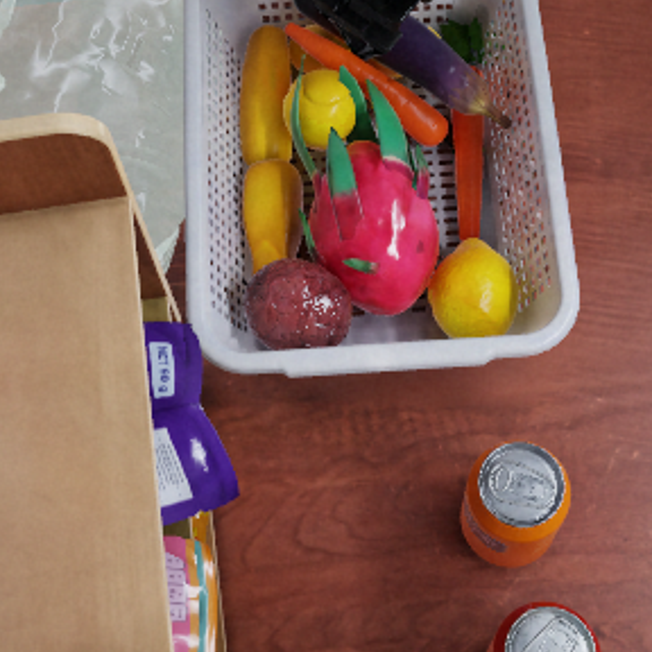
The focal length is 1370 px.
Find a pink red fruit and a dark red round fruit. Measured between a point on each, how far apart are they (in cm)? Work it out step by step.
Pink red fruit: at (372, 247), depth ≈ 96.9 cm
Dark red round fruit: at (290, 309), depth ≈ 95.3 cm
Offset in the image plane ≈ 7.1 cm
Depth offset = 96.9 − 95.3 = 1.6 cm
Total distance = √(offset in the image plane² + depth offset²) = √(7.1² + 1.6²) = 7.3 cm
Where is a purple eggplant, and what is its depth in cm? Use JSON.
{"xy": [435, 59], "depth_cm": 103.1}
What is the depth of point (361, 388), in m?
1.02
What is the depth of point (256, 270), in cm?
102.8
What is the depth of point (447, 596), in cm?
95.1
